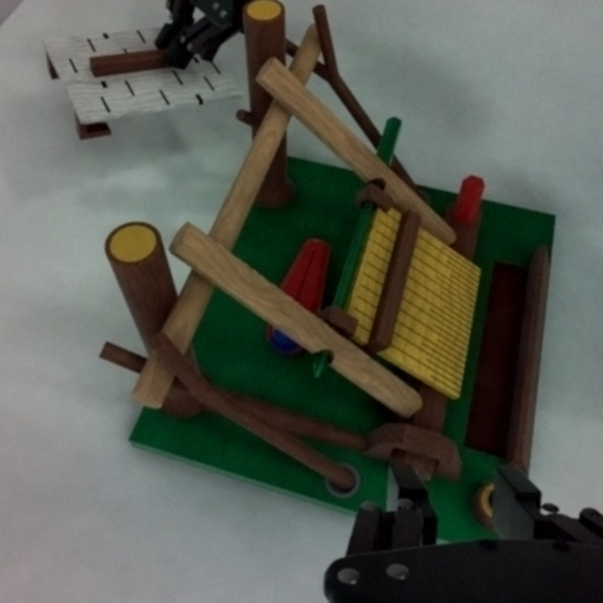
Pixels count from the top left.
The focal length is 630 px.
Seen from the camera, the rafter @ [371, 169] lies at a depth of 38.5 centimeters.
Between the thatch @ [426, 293] and the square panel @ [103, 83], the greater distance from the camera belongs to the square panel.
As for the ridge pole @ [267, 131] and the spot at [479, 288], the farther away is the spot at [479, 288].
Compared with the forked stick @ [276, 436], the spot at [131, 179] is farther from the lens by 18.0 centimeters.
In camera coordinates, the spot at [228, 389] has a depth of 39.4 centimeters.
